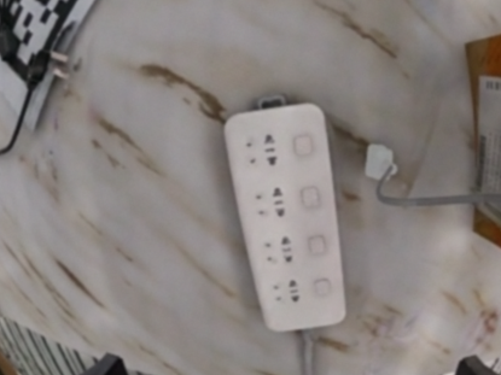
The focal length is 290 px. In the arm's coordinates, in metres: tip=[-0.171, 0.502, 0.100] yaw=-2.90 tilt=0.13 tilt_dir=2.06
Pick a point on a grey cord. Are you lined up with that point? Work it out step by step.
Grey cord: at (396, 200)
Where the gripper would land: (286, 215)
Gap right in the picture ≈ 0.060 m
Gap up in the picture ≈ 0.033 m
Picture right, in the arm's axes = (cos(yaw), sin(yaw)) = (cos(-2.90), sin(-2.90)) = (-0.971, -0.239)
Picture up, in the arm's axes = (-sin(yaw), cos(yaw)) = (0.239, -0.971)
Move = gap right × picture right + gap up × picture up = 0.060 × (-0.971, -0.239) + 0.033 × (0.239, -0.971) = (-0.050, -0.046) m
Goal = tip + move = (-0.171, 0.502) + (-0.050, -0.046) = (-0.221, 0.456) m
Length of the move = √((-0.050)² + (-0.046)²) = 0.068 m
Lined up (within 0.02 m)? 0.068 ≥ 0.02, so no
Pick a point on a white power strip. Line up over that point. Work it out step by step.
White power strip: at (279, 136)
Where the gripper would land: (286, 215)
Gap right in the picture ≈ -0.005 m
Gap up in the picture ≈ 0.062 m
Picture right, in the arm's axes = (cos(yaw), sin(yaw)) = (cos(-2.90), sin(-2.90)) = (-0.971, -0.239)
Picture up, in the arm's axes = (-sin(yaw), cos(yaw)) = (0.239, -0.971)
Move = gap right × picture right + gap up × picture up = -0.005 × (-0.971, -0.239) + 0.062 × (0.239, -0.971) = (0.020, -0.059) m
Goal = tip + move = (-0.171, 0.502) + (0.020, -0.059) = (-0.151, 0.443) m
Length of the move = √(0.020² + (-0.059)²) = 0.062 m
Lined up to begin with (within 0.02 m)? 0.062 ≥ 0.02, so no
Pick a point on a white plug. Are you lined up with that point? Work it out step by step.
White plug: at (374, 170)
Where the gripper would land: (286, 215)
Gap right in the picture ≈ 0.066 m
Gap up in the picture ≈ 0.038 m
Picture right, in the arm's axes = (cos(yaw), sin(yaw)) = (cos(-2.90), sin(-2.90)) = (-0.971, -0.239)
Picture up, in the arm's axes = (-sin(yaw), cos(yaw)) = (0.239, -0.971)
Move = gap right × picture right + gap up × picture up = 0.066 × (-0.971, -0.239) + 0.038 × (0.239, -0.971) = (-0.055, -0.053) m
Goal = tip + move = (-0.171, 0.502) + (-0.055, -0.053) = (-0.226, 0.449) m
Length of the move = √((-0.055)² + (-0.053)²) = 0.076 m
Lined up (within 0.02 m)? 0.076 ≥ 0.02, so no
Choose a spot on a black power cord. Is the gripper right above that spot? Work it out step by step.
Black power cord: at (7, 56)
Where the gripper would land: (286, 215)
Gap right in the picture ≈ -0.335 m
Gap up in the picture ≈ 0.169 m
Picture right, in the arm's axes = (cos(yaw), sin(yaw)) = (cos(-2.90), sin(-2.90)) = (-0.971, -0.239)
Picture up, in the arm's axes = (-sin(yaw), cos(yaw)) = (0.239, -0.971)
Move = gap right × picture right + gap up × picture up = -0.335 × (-0.971, -0.239) + 0.169 × (0.239, -0.971) = (0.366, -0.084) m
Goal = tip + move = (-0.171, 0.502) + (0.366, -0.084) = (0.195, 0.418) m
Length of the move = √(0.366² + (-0.084)²) = 0.376 m
Lined up (within 0.02 m)? 0.376 ≥ 0.02, so no
